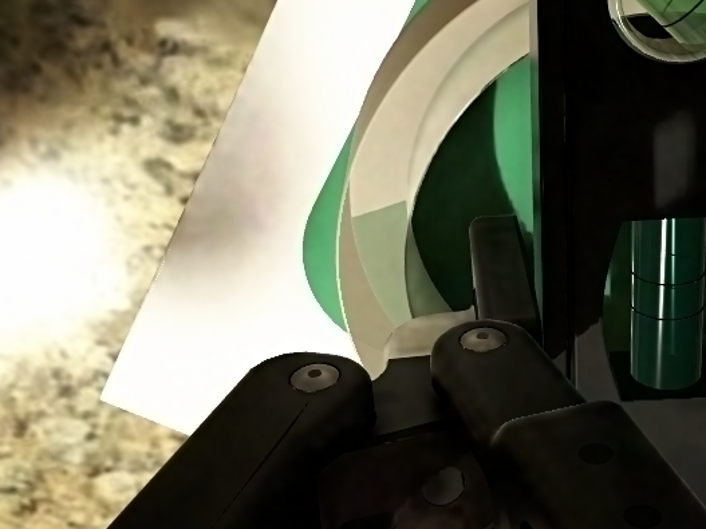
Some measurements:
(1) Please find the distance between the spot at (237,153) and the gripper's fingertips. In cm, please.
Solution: The fingertips are 7.7 centimeters from the spot at (237,153).
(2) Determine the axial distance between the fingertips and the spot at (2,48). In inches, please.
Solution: 4.0 inches along the approach axis.
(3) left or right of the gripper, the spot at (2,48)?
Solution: For the spot at (2,48), it's left.
